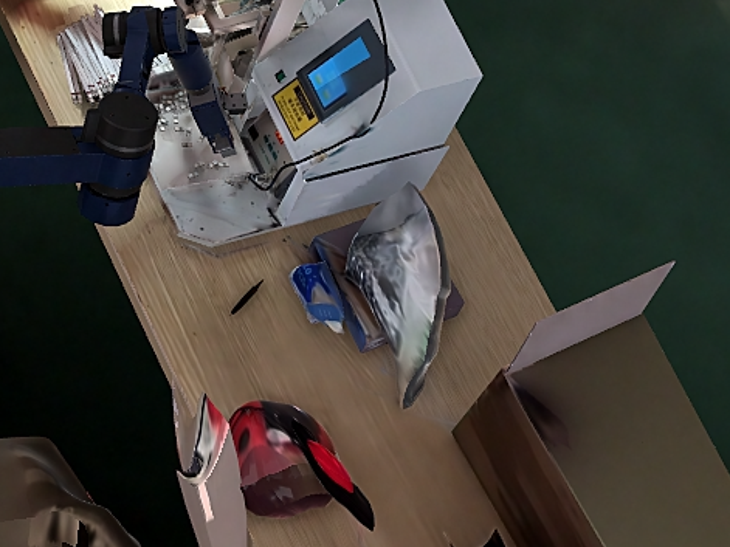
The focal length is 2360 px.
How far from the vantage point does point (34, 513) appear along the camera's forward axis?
3287 millimetres

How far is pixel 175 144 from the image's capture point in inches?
136.93

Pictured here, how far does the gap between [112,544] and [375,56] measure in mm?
772

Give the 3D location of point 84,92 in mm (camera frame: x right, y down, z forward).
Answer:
(-416, -269, 3494)

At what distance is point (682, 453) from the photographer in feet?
10.643

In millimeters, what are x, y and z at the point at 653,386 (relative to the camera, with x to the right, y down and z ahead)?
(400, 157, 3285)

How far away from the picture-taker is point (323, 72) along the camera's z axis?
3344mm

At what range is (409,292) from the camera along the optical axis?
11.052 feet

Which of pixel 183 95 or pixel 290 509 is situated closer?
pixel 290 509

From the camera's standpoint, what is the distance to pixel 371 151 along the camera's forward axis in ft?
11.076

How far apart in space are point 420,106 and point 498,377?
1.306 ft

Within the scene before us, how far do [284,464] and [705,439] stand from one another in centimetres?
58.5

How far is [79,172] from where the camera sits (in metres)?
2.815

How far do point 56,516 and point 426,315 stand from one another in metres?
0.595

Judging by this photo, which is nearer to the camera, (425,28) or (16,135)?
(16,135)

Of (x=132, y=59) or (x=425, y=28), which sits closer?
(x=132, y=59)

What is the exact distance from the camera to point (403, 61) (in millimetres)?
3289
